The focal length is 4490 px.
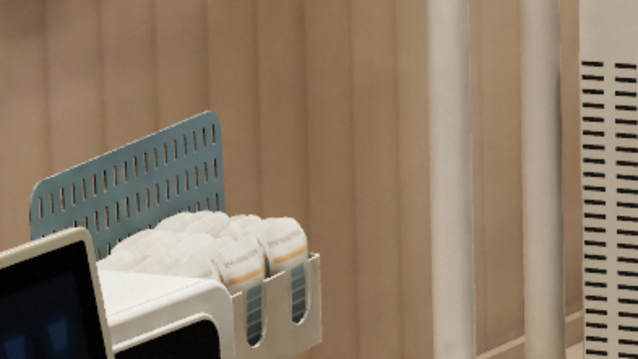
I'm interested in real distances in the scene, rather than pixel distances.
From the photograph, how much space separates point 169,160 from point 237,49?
53.9 centimetres

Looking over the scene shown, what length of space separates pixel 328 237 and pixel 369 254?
0.234 ft

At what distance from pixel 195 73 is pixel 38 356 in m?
1.109

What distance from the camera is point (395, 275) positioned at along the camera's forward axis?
12.554ft

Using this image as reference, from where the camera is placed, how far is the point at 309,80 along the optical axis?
367.8 cm

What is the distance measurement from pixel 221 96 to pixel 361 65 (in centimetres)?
22.0

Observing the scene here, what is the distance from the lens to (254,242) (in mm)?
2961

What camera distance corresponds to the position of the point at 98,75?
3407mm

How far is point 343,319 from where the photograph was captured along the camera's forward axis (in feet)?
12.321

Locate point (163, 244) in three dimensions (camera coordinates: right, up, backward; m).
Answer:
(-0.102, -0.043, -2.949)

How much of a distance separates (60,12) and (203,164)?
0.999 ft

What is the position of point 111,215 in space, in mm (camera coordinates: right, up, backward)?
(-137, -24, -2966)

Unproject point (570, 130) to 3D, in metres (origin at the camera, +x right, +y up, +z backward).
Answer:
(0.229, 0.044, -4.087)

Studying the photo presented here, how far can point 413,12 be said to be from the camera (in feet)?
12.527

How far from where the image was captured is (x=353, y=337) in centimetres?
377.2

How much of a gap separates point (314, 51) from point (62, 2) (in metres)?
0.375

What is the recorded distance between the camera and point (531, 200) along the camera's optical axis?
11.814 feet

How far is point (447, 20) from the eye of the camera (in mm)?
3439
